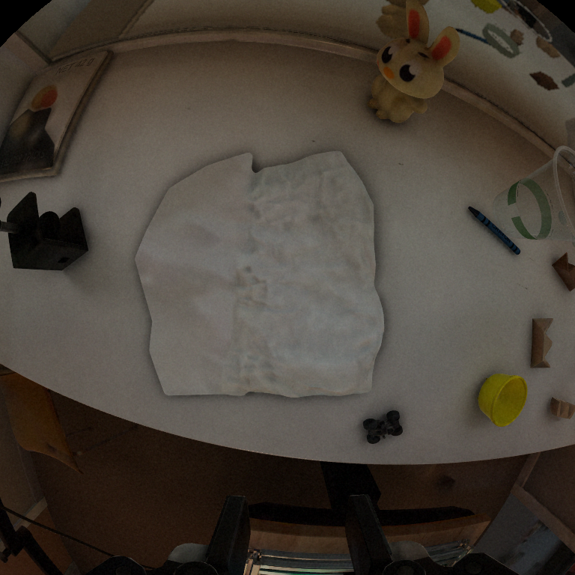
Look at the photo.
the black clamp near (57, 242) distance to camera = 0.182 m
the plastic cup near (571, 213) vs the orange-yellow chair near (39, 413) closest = The plastic cup
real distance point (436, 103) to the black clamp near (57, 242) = 0.412 m
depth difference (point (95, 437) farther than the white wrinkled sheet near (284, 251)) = 0.843 m
